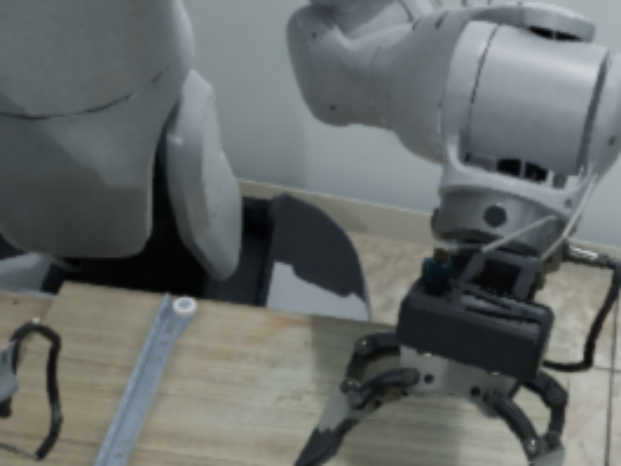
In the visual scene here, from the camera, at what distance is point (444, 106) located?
1.993ft

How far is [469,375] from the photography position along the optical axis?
1.877 ft

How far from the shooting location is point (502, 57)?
0.596 m

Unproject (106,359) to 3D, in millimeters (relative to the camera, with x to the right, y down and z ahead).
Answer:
(-160, 101, 879)

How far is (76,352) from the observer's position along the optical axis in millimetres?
885

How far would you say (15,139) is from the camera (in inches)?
37.66

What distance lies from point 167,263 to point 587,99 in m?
0.944

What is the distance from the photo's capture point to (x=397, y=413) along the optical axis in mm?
832

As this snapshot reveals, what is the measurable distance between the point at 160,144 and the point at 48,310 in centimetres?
19.4

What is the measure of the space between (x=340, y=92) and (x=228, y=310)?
0.208 metres

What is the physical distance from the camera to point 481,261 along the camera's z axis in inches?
21.10

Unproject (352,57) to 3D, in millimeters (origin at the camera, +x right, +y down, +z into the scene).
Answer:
(33, -133, 831)

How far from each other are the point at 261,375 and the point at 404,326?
15.23 inches

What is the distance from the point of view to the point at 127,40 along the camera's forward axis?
0.921m
